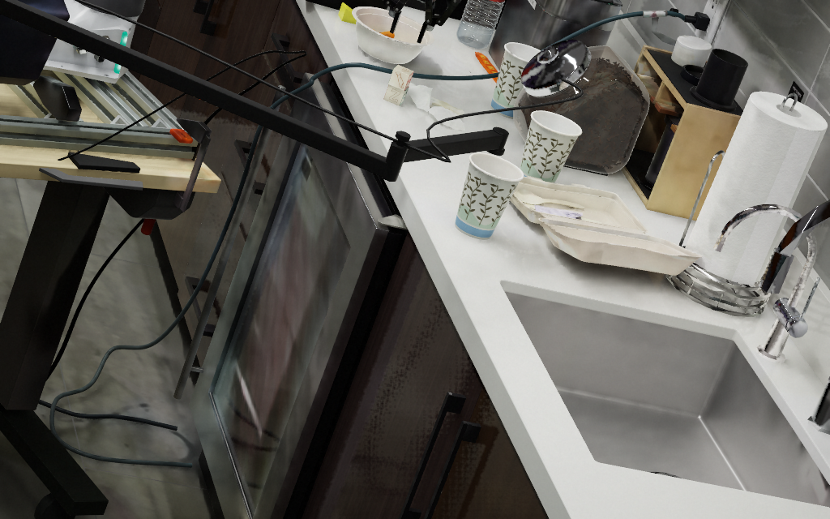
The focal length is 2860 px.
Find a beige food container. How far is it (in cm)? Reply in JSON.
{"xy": [624, 247], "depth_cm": 445.6}
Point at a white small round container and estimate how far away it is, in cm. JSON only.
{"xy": [696, 47], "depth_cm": 494.5}
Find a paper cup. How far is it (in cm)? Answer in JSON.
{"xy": [477, 196], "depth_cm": 443.4}
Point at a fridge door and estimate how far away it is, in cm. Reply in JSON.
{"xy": [280, 422], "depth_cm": 481.2}
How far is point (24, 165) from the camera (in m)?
4.413
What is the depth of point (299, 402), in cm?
470.9
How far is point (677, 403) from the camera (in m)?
4.533
